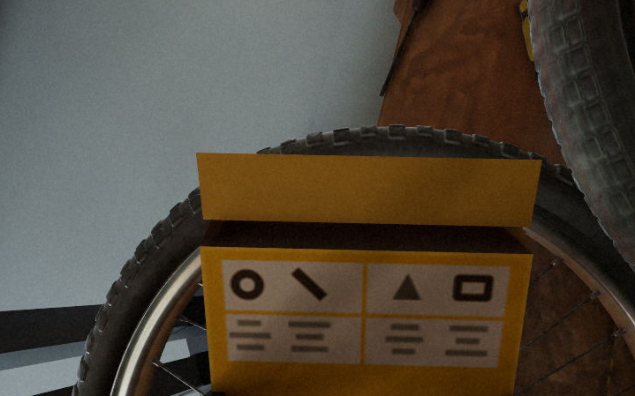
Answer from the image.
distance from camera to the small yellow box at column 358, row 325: 8.7 centimetres
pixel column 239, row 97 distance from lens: 150.4 centimetres
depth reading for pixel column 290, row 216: 8.5 centimetres
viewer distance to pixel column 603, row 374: 31.2 centimetres
